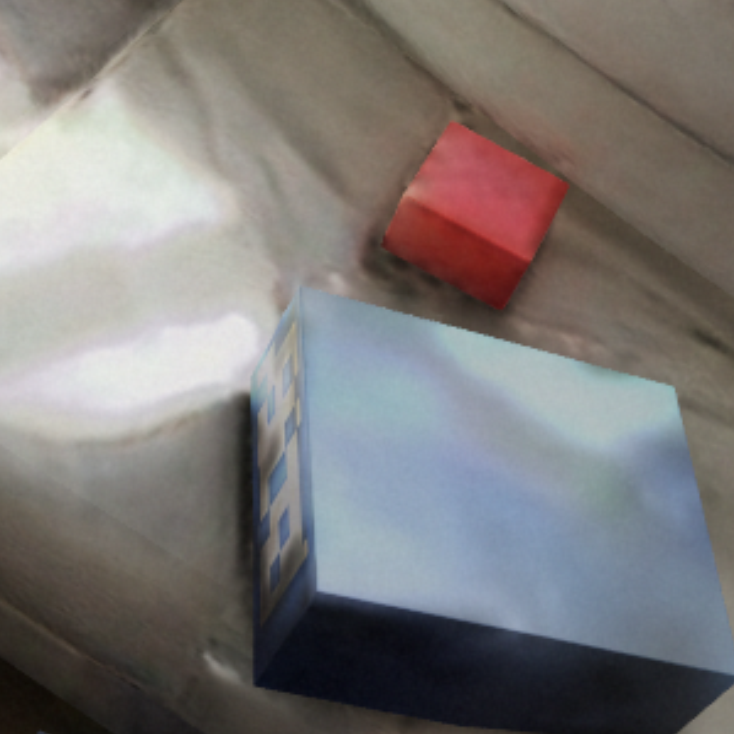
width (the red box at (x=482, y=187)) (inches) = 4.5
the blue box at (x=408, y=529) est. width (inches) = 13.0
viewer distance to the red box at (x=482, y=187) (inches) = 48.4
